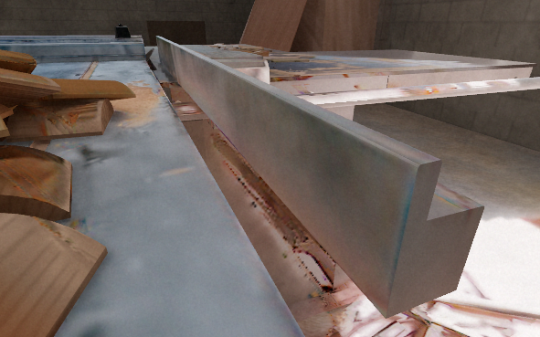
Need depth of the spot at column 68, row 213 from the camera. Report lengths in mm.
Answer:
Somewhere near 219 mm.
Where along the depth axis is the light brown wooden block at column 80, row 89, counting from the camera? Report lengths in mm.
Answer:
Close to 417 mm.
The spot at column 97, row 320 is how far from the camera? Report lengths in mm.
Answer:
Estimated at 143 mm.
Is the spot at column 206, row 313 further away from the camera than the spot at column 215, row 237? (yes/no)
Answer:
no
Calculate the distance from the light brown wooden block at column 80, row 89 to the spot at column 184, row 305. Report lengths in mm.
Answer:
370 mm or so.
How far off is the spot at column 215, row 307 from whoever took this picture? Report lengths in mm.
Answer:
Somewhere near 149 mm.
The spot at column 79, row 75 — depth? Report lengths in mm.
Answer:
Approximately 831 mm.
